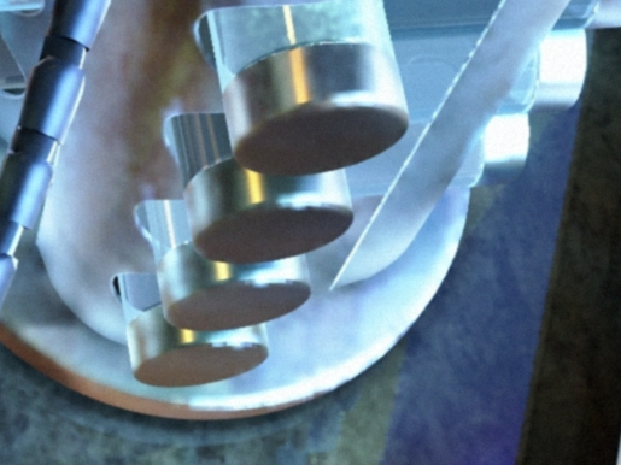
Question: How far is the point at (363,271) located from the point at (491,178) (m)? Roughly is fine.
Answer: Roughly 0.05 m

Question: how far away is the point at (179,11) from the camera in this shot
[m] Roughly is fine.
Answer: Roughly 0.50 m

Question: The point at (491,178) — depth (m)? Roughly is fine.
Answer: Roughly 0.70 m

